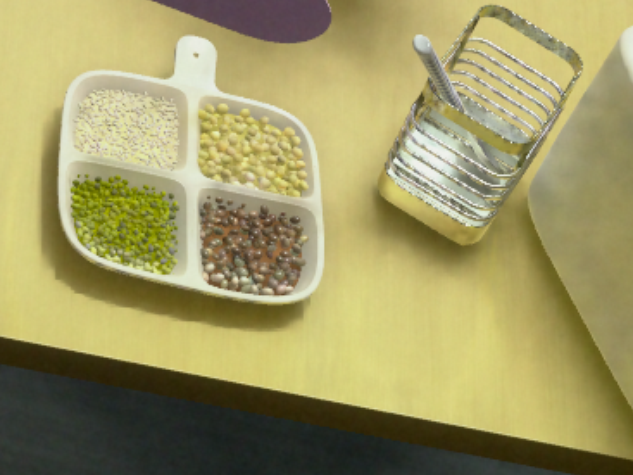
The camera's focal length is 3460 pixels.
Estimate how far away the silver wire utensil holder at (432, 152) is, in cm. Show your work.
True size ≈ 13.8 cm
Edges: (419, 220), (537, 27)
Apparent size = √((537 - 419)² + (220 - 27)²) = 226 px
Distance from the camera = focal length · true size / apparent size = 3460 · 13.8 / 226 = 211.3 cm
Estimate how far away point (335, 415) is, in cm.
200.6
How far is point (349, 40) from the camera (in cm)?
219.6
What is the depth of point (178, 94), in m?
2.087
